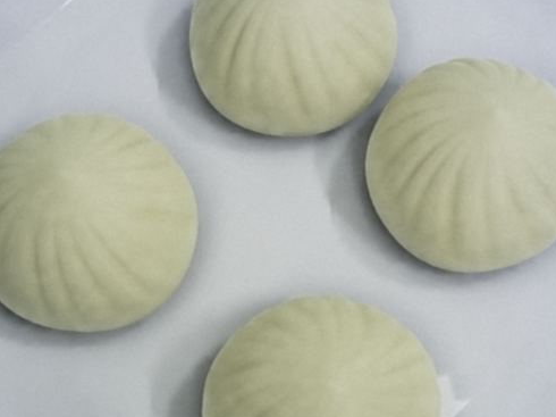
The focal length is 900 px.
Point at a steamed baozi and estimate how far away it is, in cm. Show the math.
Position in the image: (310, 374)
Opposite edges: (202, 416), (441, 416)
Apparent span = 441 - 202 = 239 px
True span ≈ 7.5 cm
Depth = focal length · true span / apparent span = 900 · 7.5 / 239 = 28.2 cm
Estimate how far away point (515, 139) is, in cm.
29.1
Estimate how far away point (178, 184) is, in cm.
31.0
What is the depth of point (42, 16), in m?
0.356
